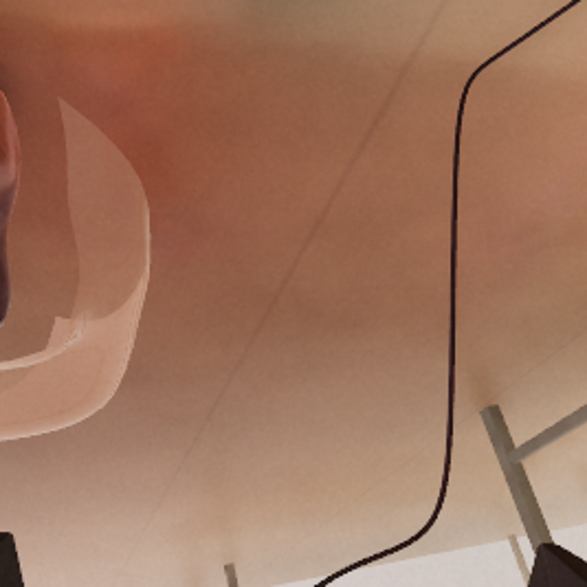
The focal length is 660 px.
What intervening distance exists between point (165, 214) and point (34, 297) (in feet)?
0.77

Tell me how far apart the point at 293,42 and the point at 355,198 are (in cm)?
26.6

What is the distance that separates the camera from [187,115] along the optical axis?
0.72 meters

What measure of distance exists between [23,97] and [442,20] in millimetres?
413

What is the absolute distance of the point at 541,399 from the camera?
187.5cm

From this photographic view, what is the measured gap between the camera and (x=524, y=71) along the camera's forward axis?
2.591 feet

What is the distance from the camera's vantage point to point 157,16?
0.62 m

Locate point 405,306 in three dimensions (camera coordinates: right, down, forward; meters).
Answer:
(0.198, 0.029, 1.196)

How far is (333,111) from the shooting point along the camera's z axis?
2.506 feet

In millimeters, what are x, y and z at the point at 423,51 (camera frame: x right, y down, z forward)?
(132, -243, 729)

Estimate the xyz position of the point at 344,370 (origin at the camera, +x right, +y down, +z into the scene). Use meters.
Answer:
(0.104, 0.164, 1.368)

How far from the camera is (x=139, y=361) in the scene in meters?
1.12

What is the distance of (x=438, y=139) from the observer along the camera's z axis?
2.781 feet

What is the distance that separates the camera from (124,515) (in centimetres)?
187.9

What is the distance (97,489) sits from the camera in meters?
1.63
